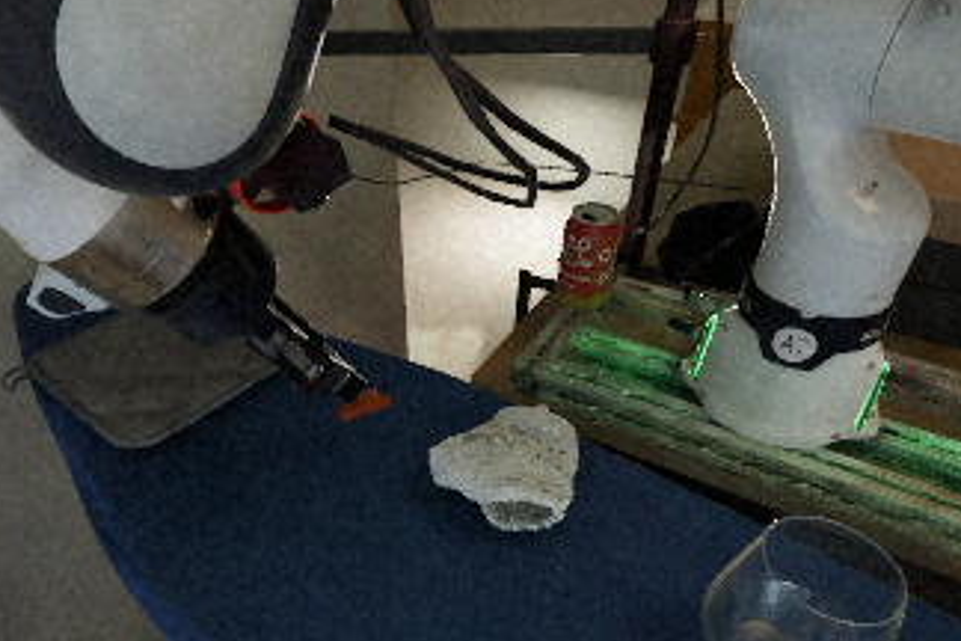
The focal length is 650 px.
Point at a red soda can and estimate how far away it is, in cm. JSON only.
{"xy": [597, 224], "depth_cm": 72.5}
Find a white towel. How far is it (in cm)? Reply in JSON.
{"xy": [496, 455], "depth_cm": 48.2}
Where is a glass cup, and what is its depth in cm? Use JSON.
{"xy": [831, 580], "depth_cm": 39.9}
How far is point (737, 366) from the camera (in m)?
0.621
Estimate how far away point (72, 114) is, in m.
0.188
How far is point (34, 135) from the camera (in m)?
0.204
